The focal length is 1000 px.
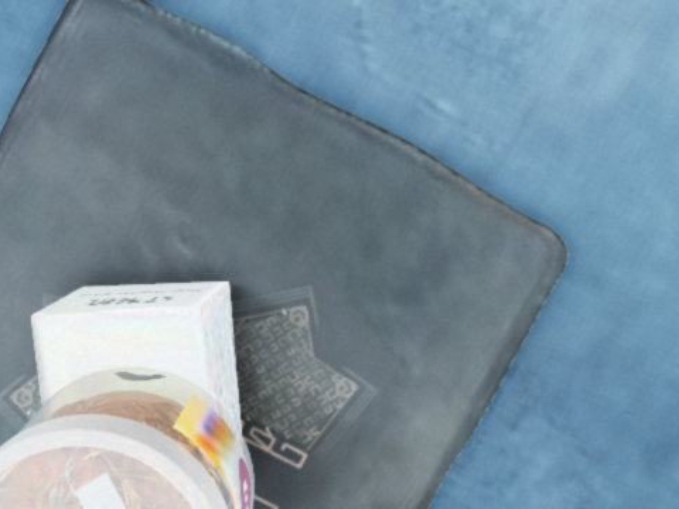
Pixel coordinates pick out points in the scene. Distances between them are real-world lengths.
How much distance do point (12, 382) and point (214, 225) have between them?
0.348 feet

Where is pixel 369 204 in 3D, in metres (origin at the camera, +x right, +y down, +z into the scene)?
(0.012, -0.020, 0.394)

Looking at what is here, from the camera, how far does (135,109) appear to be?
0.390 meters

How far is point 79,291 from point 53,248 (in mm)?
25

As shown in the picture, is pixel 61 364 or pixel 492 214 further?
pixel 492 214

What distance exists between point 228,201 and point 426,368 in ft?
0.341

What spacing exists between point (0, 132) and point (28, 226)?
0.127 ft

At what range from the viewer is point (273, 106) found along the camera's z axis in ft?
1.275

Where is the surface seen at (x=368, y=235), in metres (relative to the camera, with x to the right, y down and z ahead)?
(0.012, -0.008, 0.395)

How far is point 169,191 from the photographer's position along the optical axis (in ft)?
1.294

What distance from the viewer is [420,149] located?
390 mm

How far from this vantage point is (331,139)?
1.280 ft

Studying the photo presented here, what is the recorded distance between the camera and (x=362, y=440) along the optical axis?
0.408 metres

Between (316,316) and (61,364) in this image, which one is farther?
(316,316)

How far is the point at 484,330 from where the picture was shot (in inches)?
15.75

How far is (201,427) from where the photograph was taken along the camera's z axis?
1.031ft

